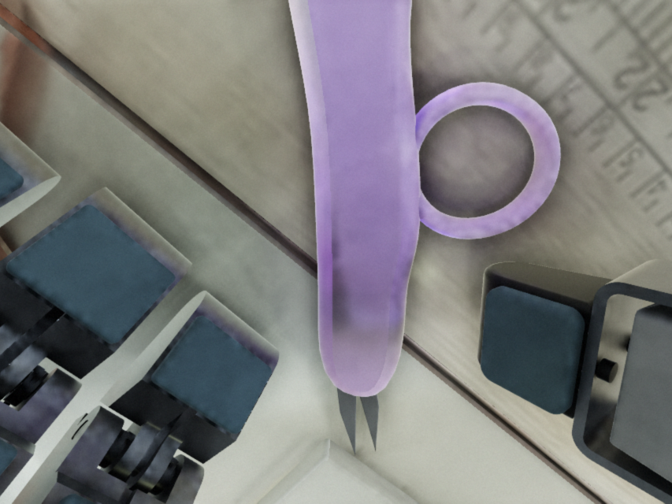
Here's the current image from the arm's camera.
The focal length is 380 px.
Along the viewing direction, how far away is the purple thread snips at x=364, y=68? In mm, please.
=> Roughly 69 mm.
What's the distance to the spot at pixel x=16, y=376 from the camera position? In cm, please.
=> Roughly 6.9 cm.
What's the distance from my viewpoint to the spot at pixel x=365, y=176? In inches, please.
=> Roughly 3.0 in.
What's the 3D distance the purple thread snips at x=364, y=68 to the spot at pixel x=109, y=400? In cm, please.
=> Roughly 8.4 cm.
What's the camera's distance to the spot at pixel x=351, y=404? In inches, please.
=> Roughly 4.1 in.
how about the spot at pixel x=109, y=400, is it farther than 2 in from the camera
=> Yes.
